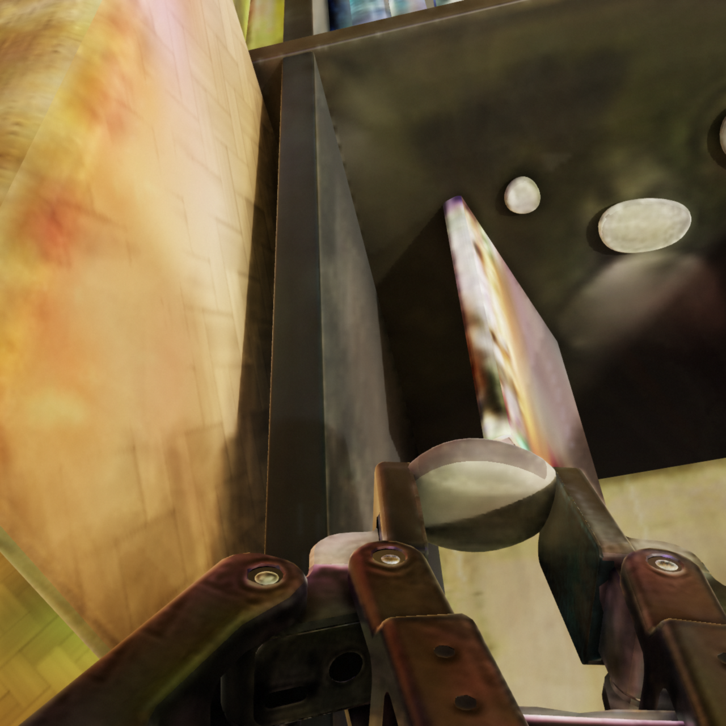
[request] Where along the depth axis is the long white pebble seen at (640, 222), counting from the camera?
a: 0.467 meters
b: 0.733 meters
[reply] a
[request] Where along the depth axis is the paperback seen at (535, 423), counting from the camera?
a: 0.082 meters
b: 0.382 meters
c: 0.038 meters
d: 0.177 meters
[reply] b
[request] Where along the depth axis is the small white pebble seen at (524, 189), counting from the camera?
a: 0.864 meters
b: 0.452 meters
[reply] b
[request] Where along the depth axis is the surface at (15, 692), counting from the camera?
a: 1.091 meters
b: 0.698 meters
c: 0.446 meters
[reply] c
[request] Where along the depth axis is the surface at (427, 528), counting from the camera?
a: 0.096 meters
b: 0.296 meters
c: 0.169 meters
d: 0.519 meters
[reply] c
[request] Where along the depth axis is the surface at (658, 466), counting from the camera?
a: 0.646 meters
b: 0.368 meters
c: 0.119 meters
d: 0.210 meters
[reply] a
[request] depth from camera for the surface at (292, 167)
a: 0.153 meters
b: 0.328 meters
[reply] b
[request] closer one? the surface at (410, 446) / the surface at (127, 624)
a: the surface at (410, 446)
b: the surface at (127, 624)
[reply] b
